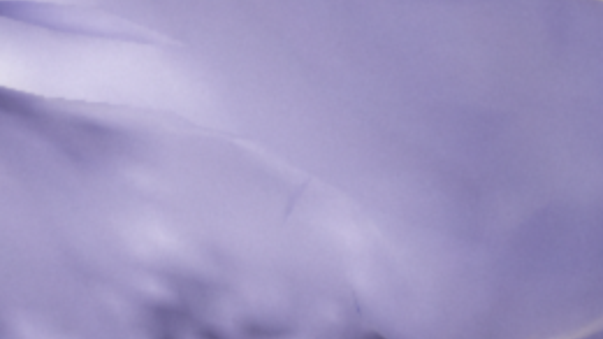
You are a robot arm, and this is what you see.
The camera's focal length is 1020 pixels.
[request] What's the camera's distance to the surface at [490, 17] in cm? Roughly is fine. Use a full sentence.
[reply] The distance from the camera to the surface at [490, 17] is 7 centimetres.
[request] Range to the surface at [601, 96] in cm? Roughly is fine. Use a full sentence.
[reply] The camera is separated from the surface at [601, 96] by 7 centimetres.
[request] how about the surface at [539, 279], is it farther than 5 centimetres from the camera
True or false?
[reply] true
